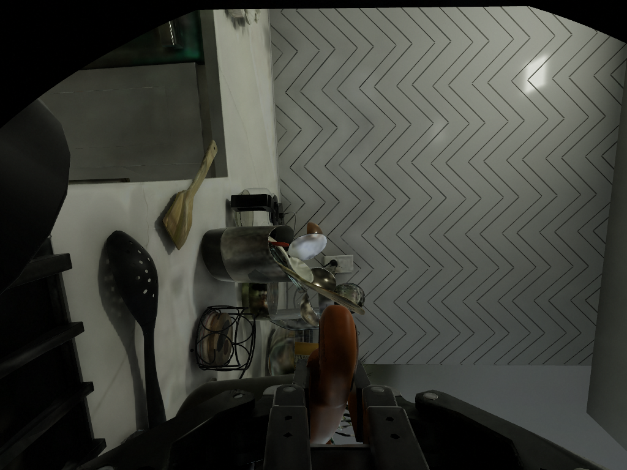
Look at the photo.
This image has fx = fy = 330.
Query: The steel utensil pot @ (234, 249) vs the stove grate @ (68, 347): how much deeper into the scene is the first?
Result: ~12.1 inches
Query: Range to the wire basket @ (200, 322)?
Result: ~22.8 inches
Query: Give me the range from the camera to the wooden spatula @ (182, 223).
Result: ~20.6 inches
Query: Can you estimate how far the stove grate @ (68, 347) is from the steel utensil pot @ (234, 249)?
Result: ~12.7 inches
Query: Depth estimate for the spot at (526, 114), please.
Result: ~50.6 inches
Query: depth check: the black spoon @ (144, 317) beyond the spot at (264, 372)? (Y/N)
Result: N
Query: Of the two, the spot at (375, 156) and the spot at (237, 95), which is closest to the camera?
Result: the spot at (237, 95)
